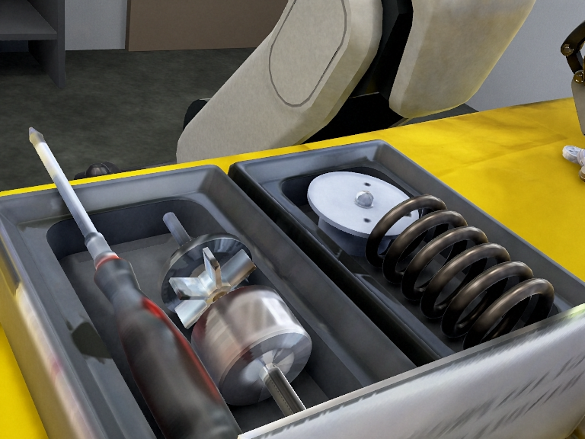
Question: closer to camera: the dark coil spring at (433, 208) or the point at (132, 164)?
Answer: the dark coil spring at (433, 208)

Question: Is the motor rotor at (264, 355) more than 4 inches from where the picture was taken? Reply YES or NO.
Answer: YES

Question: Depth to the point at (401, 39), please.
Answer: approximately 25.5 inches

